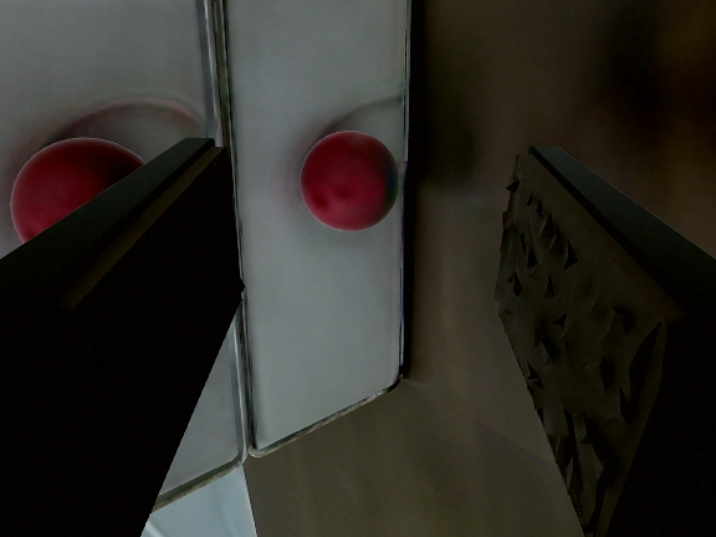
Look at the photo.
the spot at (485,91) camera range ... 6.9 in.
camera depth of the spot at (576,240) ... 2.1 in.
sensor-to-spot at (230,252) distance ... 3.2 in.
less depth (the spot at (218,34) vs the spot at (436,169)) ... The spot at (218,34).
depth of the spot at (65,137) ... 5.0 in.
